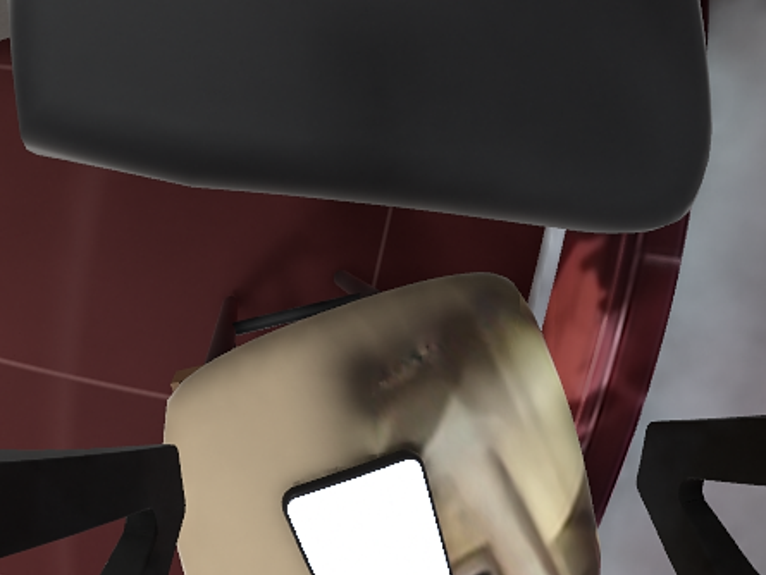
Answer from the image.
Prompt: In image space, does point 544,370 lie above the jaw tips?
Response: yes

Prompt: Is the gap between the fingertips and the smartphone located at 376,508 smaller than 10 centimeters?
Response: no

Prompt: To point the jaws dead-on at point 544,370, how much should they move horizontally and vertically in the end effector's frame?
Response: 9.3 centimeters right; 3.6 centimeters down

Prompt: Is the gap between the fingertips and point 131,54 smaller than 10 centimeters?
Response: no

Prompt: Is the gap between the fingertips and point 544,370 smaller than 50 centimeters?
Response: yes

